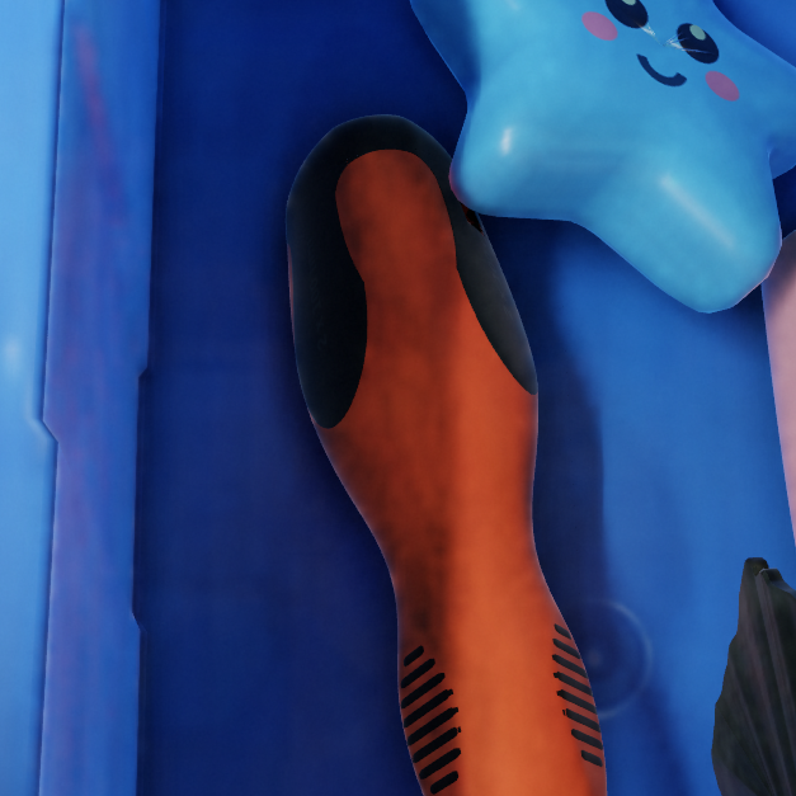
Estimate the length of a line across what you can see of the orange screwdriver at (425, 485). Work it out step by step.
Actual size ≈ 2.4 cm
Edges: (355, 506), (536, 454)
Apparent size = √((536 - 355)² + (506 - 454)²) = 188 px
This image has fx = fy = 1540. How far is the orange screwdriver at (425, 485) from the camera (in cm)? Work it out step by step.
Depth = focal length × actual size / apparent size = 1540 × 2.4 / 188 = 19.7 cm
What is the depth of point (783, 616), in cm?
8.6
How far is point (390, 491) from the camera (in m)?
0.190
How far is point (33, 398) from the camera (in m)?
0.112
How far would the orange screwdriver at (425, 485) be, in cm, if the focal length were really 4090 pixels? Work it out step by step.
Depth = focal length × actual size / apparent size = 4090 × 2.4 / 188 = 52.2 cm
